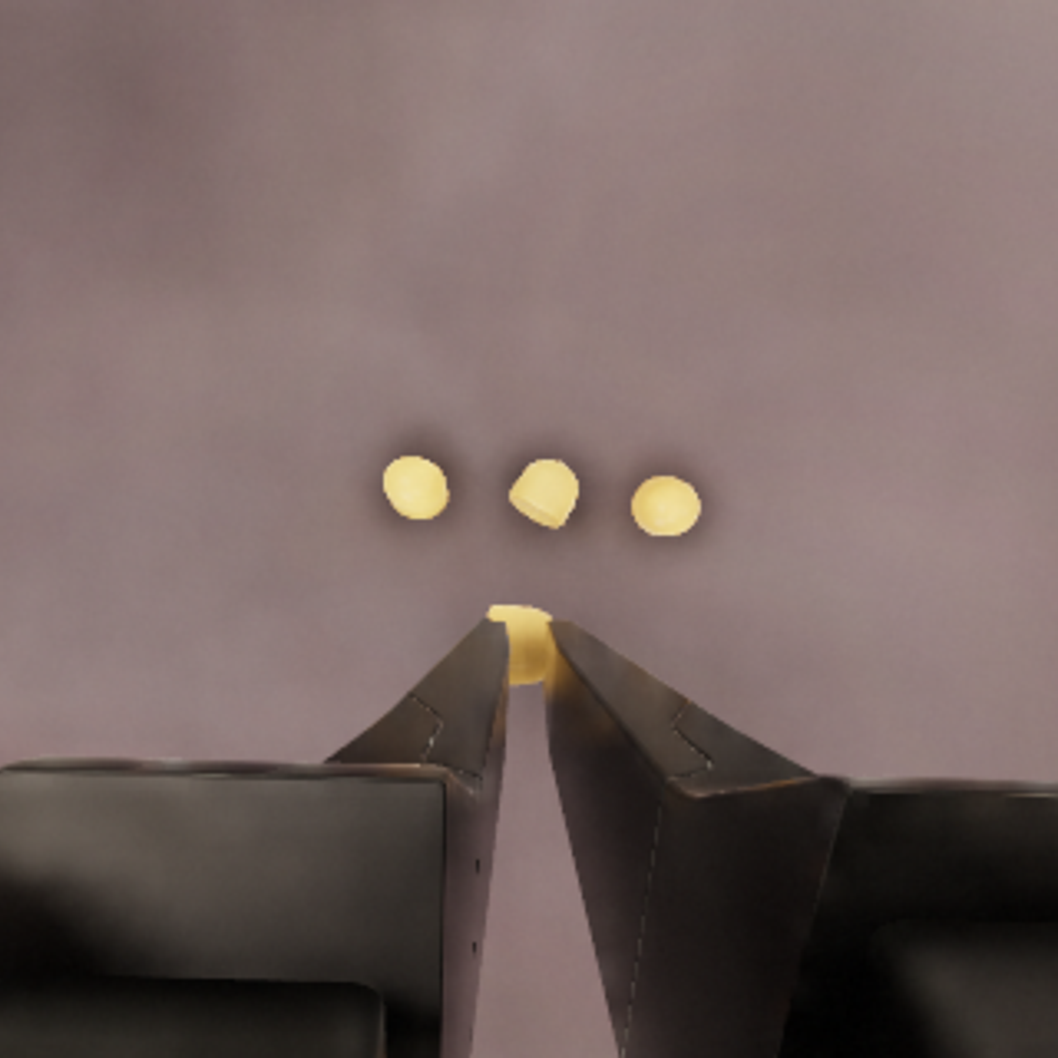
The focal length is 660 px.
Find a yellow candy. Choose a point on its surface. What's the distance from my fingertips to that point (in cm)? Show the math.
Where the fingertips would meet: at (523, 650), depth ≈ 11.1 cm
Yellow candy: at (520, 672), depth ≈ 10.5 cm
Ahead = object depth - fingertip depth = 10.5 - 11.1 = -0.6 cm
Right of the fingertips ≈ -0.1 cm
Down from the fingertips ≈ 0.2 cm
Straight-line distance = √(ahead² + right² + down²) = √((-0.6)² + (-0.1)² + 0.2²) = 0.6 cm
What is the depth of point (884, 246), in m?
0.14
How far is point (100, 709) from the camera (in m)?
0.15
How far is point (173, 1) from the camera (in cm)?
14.5
